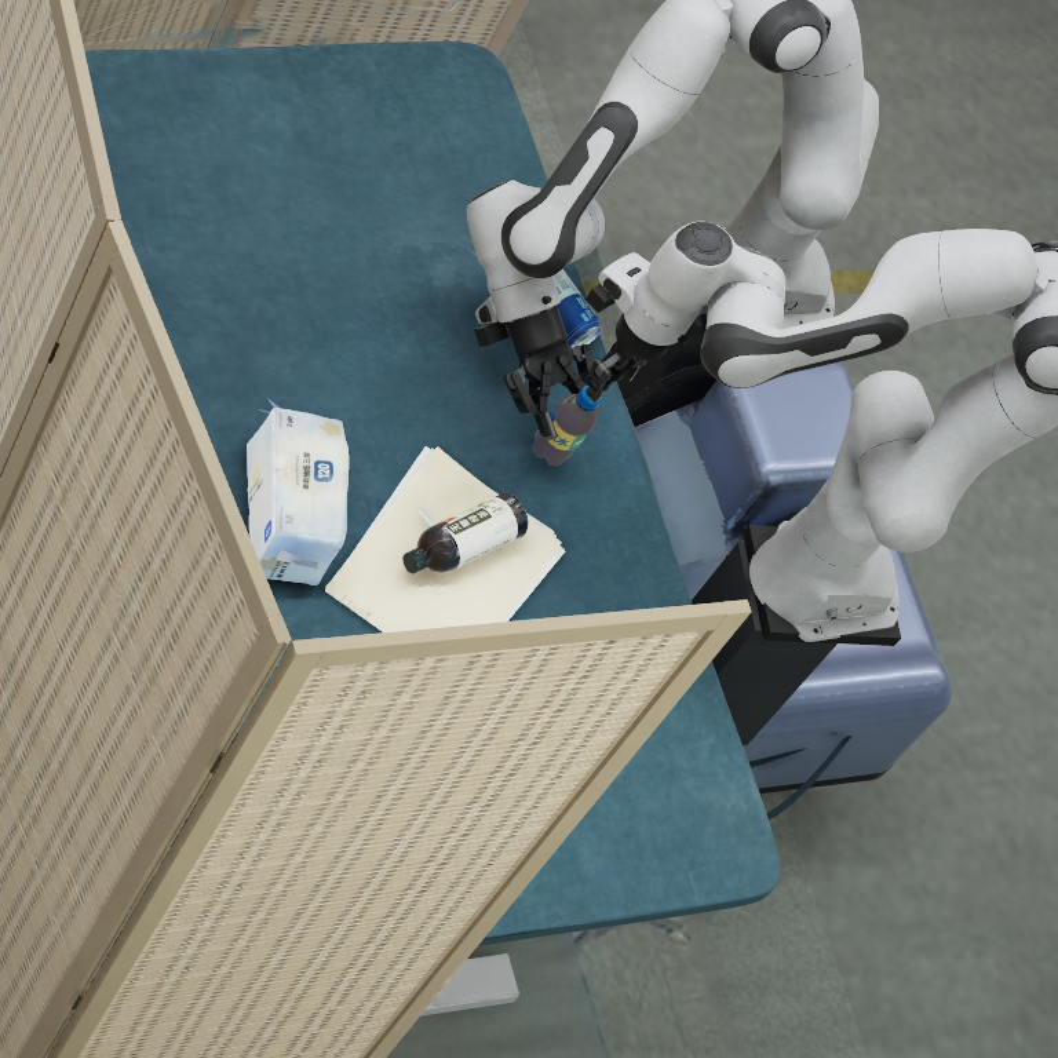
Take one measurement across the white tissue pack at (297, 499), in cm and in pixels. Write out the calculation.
Real span ≈ 22.5 cm
Opposite edges: (297, 412), (297, 582)
Apparent span = 582 - 412 = 170 px
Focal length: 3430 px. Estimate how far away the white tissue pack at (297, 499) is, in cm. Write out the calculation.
Distance from the camera = focal length * real span / apparent span = 3430 * 22.5 / 170 = 454.0 cm
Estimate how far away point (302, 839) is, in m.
3.743
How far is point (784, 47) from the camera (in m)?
4.418
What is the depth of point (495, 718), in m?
3.594
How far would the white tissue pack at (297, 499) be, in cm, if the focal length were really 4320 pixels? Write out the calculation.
Distance from the camera = focal length * real span / apparent span = 4320 * 22.5 / 170 = 571.8 cm
